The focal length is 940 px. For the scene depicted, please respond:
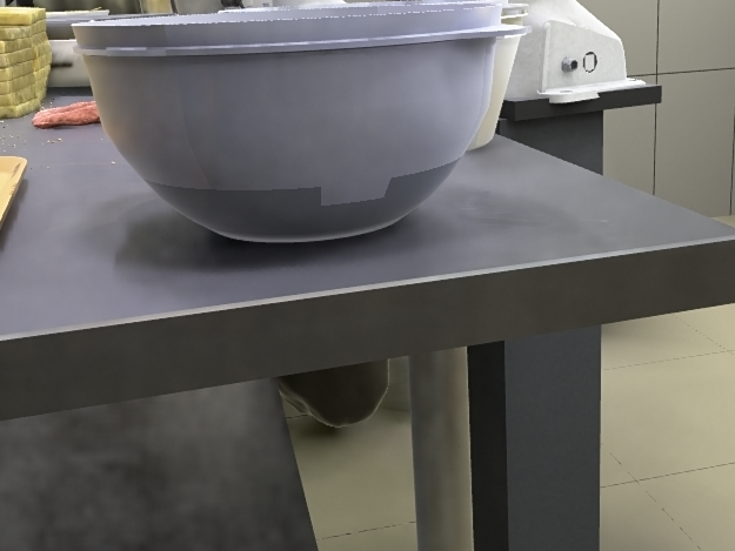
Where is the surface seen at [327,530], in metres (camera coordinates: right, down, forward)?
(-0.074, 0.477, 1.773)

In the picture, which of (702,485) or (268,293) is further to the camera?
(702,485)

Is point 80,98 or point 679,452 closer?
point 80,98

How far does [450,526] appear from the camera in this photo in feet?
2.110

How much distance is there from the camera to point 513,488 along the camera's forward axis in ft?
3.722

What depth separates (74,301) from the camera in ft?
1.531

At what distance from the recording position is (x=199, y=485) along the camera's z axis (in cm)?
150.3

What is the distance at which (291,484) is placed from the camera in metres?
1.485

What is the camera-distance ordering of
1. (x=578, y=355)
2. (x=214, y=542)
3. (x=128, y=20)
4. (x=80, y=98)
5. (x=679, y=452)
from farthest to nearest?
1. (x=679, y=452)
2. (x=80, y=98)
3. (x=214, y=542)
4. (x=578, y=355)
5. (x=128, y=20)

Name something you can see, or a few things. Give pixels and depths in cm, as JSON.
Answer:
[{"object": "lavender bowl", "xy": [246, 96], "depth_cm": 46.7}]

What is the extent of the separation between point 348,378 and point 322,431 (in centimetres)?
20.6

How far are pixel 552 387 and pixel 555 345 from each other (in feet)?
0.171

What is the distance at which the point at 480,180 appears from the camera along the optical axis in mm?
691

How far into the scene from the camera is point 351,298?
461 mm

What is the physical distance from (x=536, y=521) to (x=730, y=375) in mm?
1339

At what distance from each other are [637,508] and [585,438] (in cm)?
68.7

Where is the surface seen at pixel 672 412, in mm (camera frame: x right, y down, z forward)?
(703, 318, 2131)

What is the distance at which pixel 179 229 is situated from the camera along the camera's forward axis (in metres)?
0.596
